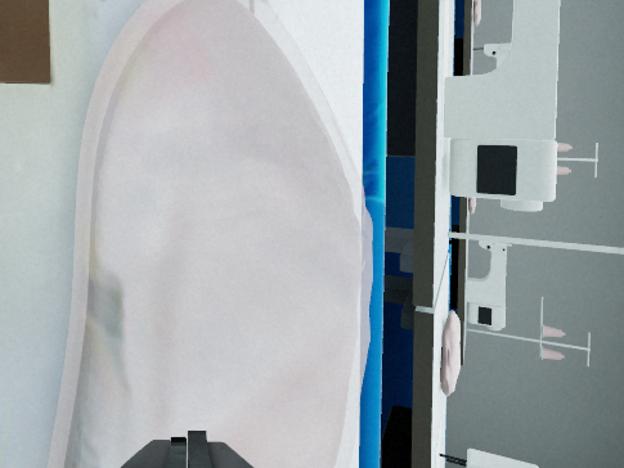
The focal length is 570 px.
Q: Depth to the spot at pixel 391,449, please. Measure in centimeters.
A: The camera is 158.1 centimeters from the spot at pixel 391,449.
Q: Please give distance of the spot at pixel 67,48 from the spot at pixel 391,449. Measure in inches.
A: About 62.1 inches apart.
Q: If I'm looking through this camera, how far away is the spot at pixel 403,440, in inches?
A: Roughly 62.5 inches.
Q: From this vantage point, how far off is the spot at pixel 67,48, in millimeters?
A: Depth: 119 millimeters.
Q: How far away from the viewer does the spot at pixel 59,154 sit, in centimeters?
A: 12.2 centimeters or so.
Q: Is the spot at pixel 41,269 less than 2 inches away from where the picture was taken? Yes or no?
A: no
